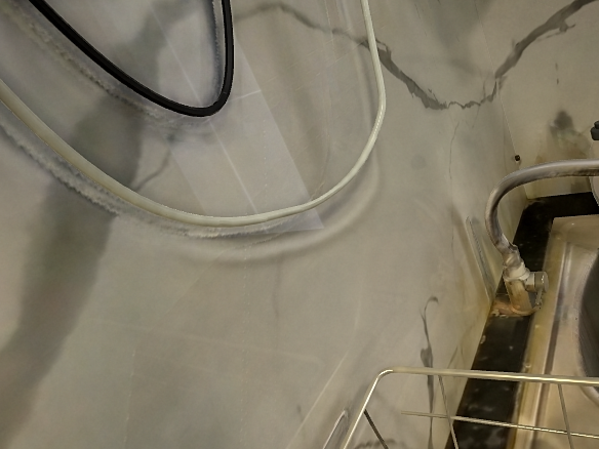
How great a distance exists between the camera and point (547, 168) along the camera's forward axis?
0.60m

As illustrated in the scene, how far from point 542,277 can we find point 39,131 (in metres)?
0.69

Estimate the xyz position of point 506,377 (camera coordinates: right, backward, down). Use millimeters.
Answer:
(167, -378, 123)

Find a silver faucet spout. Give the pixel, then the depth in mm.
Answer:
[492,225], 696 mm

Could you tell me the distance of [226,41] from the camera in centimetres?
35.6

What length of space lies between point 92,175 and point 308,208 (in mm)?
170

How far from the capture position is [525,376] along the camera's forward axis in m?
0.37

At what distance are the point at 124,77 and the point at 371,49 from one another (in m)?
0.25

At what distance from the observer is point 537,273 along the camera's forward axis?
717mm

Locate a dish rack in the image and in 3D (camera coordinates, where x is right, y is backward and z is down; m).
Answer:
(410, 369), at (0.101, -0.430, 0.131)

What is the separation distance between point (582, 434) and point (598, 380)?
0.06m

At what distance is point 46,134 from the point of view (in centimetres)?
24.9

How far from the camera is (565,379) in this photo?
0.35 metres

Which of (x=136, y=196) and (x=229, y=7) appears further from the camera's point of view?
(x=229, y=7)

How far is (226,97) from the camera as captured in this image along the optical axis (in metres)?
0.35

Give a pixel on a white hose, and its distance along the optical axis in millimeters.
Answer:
(72,155), 257 millimeters

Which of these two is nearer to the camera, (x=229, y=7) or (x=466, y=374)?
(x=229, y=7)

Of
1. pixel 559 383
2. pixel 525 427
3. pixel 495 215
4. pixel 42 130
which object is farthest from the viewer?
pixel 495 215

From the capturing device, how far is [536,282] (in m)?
0.71

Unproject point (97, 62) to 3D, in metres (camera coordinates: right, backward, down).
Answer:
(-0.116, -0.278, -0.094)
